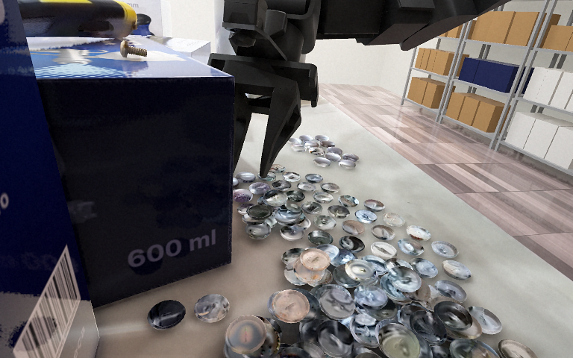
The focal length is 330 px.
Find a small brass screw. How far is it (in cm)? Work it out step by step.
Position in the image: (142, 52)
Endpoints: (120, 48), (144, 48)
Apparent size = 144 − 120 = 24 px
Real size ≈ 1.4 cm
Distance = focal length × real size ÷ apparent size = 330 × 1.4 ÷ 24 = 19.2 cm
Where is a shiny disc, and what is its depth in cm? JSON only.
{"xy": [406, 245], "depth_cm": 27.0}
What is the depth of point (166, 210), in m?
0.188
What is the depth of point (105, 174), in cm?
16.2
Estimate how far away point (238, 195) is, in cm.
31.2
